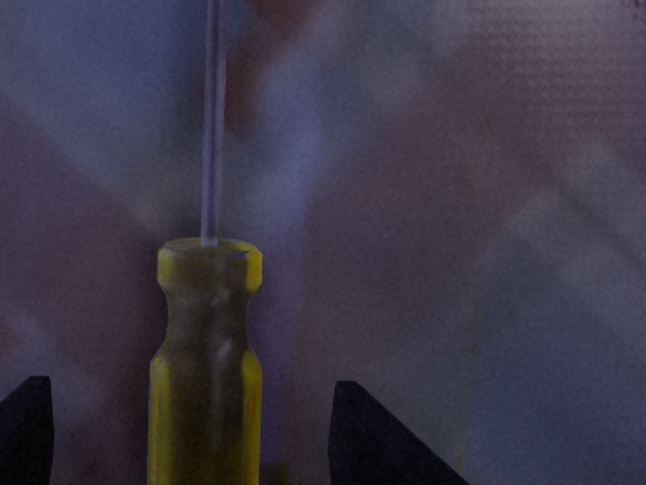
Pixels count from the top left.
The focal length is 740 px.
- So how far away from us is point column 450, row 226 in this picture? Roughly is fine.
- About 0.15m
- depth of the yellow screwdriver at column 205, row 329
Roughly is fine.
- About 0.12m
- Point column 559, row 345 vs point column 35, row 172: is the first one nearer the camera?
- No
- how far the yellow screwdriver at column 205, row 329 from point column 488, row 113
Roughly is fine.
- About 0.07m
- 0.07m — is point column 261, row 154 closer than that to the camera?
- No
- does the camera sit more than 0.3m from point column 488, row 113
- No
- How far do you reckon point column 261, row 154 is from point column 381, row 263? Roughly is fine.
- About 0.03m
